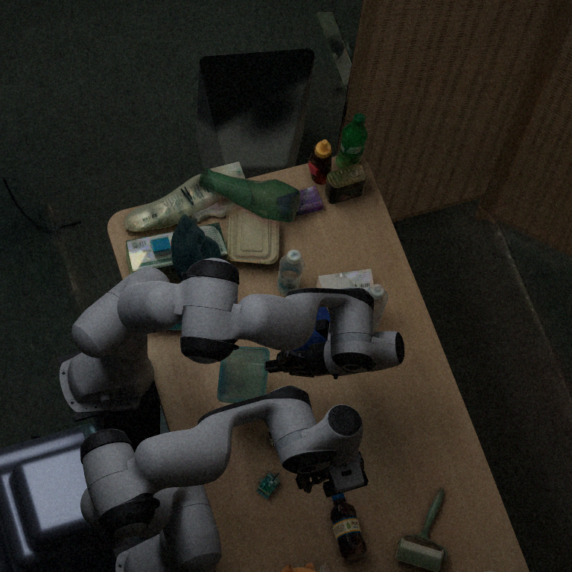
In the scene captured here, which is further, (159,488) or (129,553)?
(129,553)

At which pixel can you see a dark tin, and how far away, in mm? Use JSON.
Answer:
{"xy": [351, 176], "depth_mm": 4488}

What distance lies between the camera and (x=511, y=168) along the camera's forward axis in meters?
5.137

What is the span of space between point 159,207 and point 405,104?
2.378ft

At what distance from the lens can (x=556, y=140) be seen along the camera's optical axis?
4.903m

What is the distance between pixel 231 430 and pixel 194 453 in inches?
4.77

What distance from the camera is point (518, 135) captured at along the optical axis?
499.3 cm

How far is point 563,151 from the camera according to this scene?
4.921 meters

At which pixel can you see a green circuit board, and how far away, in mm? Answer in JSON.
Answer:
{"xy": [266, 483], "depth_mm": 4169}

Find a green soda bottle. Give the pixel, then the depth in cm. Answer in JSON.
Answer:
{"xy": [354, 134], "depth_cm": 443.9}

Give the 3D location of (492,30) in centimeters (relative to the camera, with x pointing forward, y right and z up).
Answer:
(448.2, 51.6, 63.8)

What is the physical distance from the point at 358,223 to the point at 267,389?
1.696ft

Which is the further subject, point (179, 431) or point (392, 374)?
point (392, 374)

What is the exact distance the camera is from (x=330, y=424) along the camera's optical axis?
357.9 centimetres

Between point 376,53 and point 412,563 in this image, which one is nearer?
point 412,563

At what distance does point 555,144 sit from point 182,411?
137.2cm

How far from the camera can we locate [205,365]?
4313 millimetres

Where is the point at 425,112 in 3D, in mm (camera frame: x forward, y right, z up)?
(4760, 370, 461)

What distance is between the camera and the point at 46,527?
4068 mm

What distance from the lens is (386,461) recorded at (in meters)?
4.231

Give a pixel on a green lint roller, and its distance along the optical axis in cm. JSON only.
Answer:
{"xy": [411, 553], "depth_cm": 407.7}
